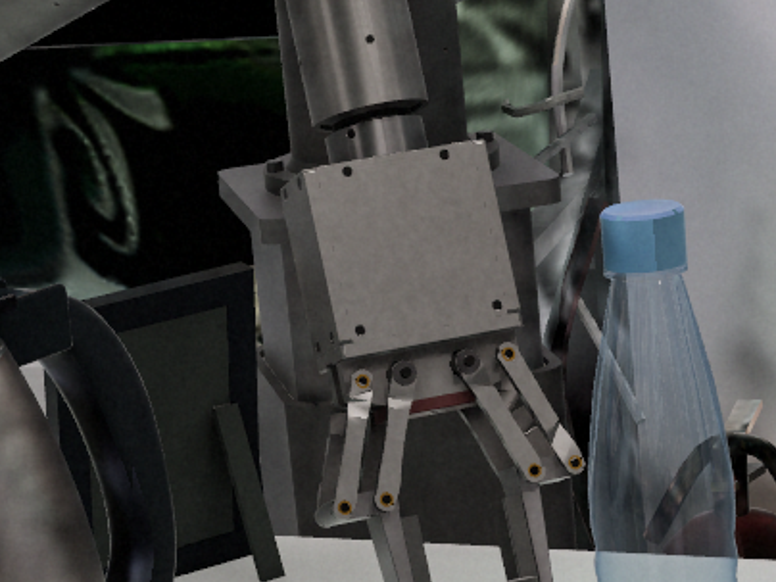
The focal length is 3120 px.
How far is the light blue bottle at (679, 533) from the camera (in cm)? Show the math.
Real size ≈ 5.3 cm
Edges: (593, 540), (735, 529)
Size in the image = √((735 − 593)² + (540 − 529)²) = 142 px
Distance = focal length × real size ÷ size in the image = 3120 × 5.3 ÷ 142 = 116.5 cm
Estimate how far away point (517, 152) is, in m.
1.79
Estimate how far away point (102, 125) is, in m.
2.74
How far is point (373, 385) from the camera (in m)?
1.30
